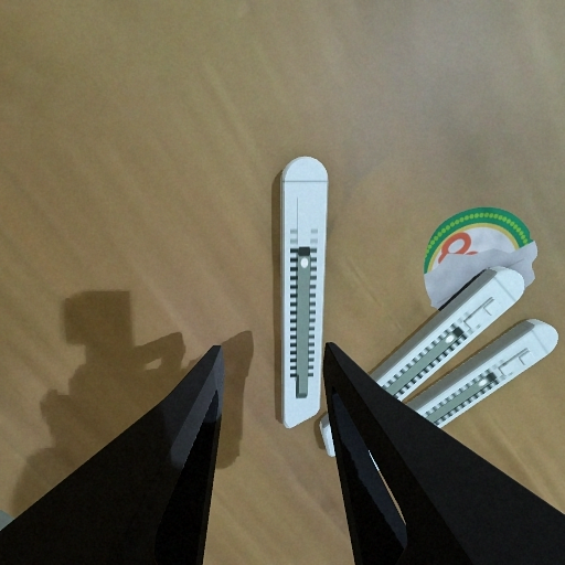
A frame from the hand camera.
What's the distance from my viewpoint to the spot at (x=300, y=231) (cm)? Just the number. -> 14.9
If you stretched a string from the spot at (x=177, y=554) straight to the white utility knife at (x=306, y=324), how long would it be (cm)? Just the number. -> 10.7
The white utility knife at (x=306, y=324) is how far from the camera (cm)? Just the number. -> 16.3
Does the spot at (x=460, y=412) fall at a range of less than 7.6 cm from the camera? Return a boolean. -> False
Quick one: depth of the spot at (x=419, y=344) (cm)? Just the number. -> 17.1
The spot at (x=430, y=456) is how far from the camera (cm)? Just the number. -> 5.2
